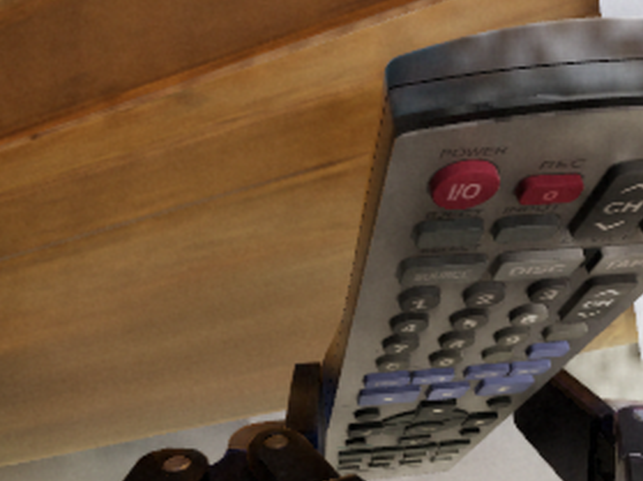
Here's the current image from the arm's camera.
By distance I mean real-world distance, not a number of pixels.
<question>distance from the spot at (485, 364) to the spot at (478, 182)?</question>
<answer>6.8 centimeters</answer>
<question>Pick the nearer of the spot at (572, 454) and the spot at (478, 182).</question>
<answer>the spot at (478, 182)</answer>
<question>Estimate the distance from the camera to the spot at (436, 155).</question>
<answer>6.7 centimeters</answer>
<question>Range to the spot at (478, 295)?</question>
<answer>9.4 centimeters</answer>
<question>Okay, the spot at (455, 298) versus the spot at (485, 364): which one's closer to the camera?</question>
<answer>the spot at (455, 298)</answer>
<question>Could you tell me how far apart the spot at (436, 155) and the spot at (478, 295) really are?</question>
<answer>3.5 centimeters</answer>
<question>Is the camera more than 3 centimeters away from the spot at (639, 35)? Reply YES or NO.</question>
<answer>YES</answer>
